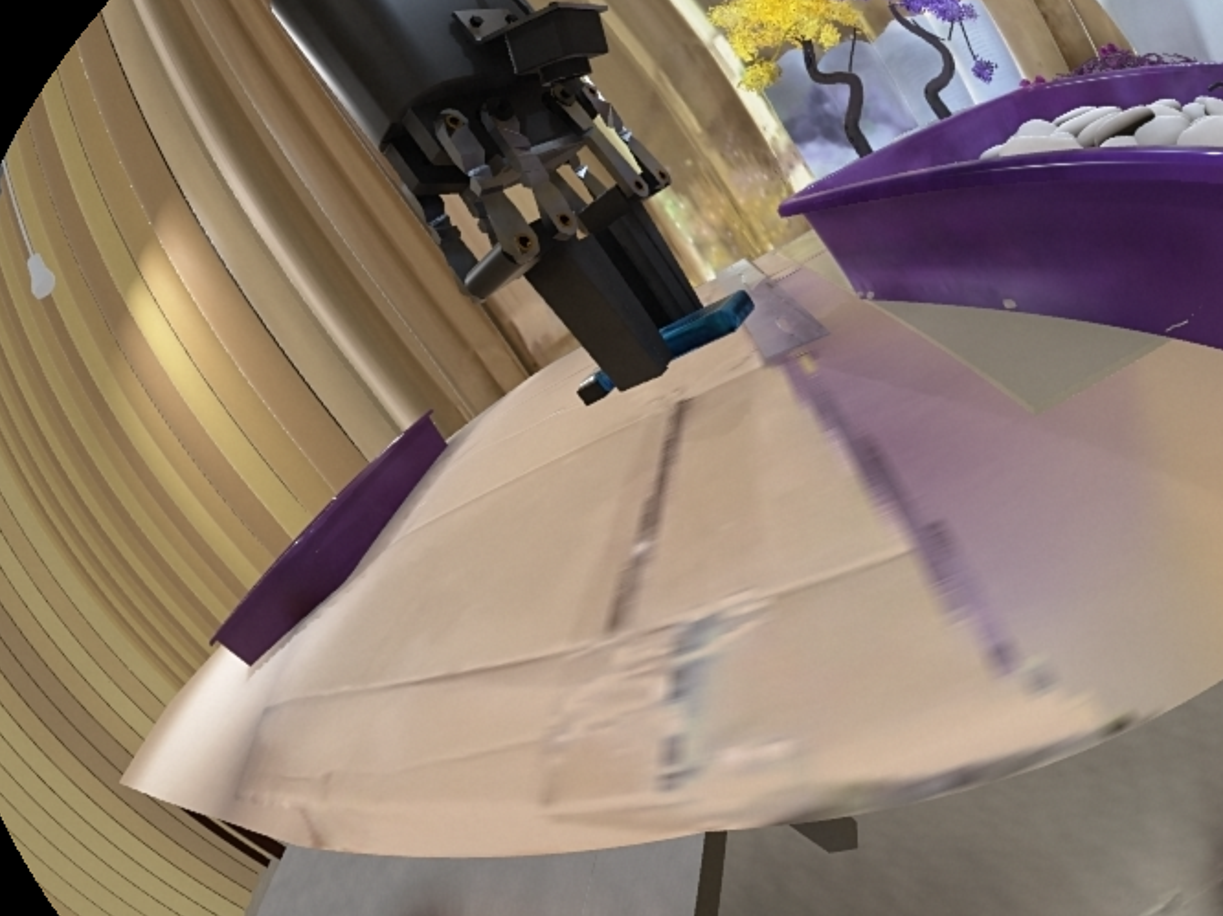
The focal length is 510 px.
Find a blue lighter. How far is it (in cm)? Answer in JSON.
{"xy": [707, 331], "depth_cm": 16.6}
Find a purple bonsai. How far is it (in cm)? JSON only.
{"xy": [942, 6], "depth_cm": 24.8}
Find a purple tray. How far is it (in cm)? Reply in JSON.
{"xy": [285, 604], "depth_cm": 31.2}
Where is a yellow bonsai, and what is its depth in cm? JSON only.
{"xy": [742, 13], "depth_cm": 26.0}
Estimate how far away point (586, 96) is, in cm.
15.7
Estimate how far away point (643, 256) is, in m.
0.177
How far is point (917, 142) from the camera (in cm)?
18.8
